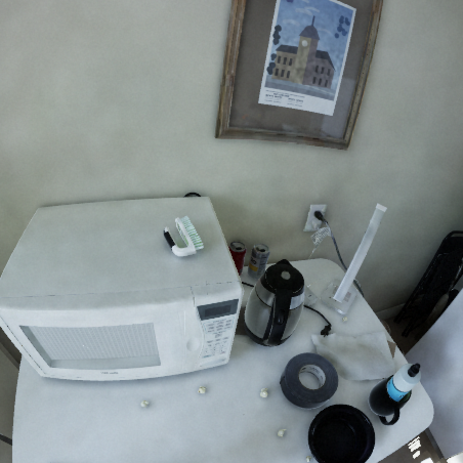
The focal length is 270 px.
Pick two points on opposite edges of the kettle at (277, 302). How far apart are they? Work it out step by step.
Actual size: about 14.9 cm
Opposite edges: (252, 290), (301, 315)
Apparent size = sqrt((301 - 252)^2 + (315 - 290)^2) = 55 px
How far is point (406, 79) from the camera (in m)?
0.693
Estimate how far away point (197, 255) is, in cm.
57.4
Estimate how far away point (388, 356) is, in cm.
74.4
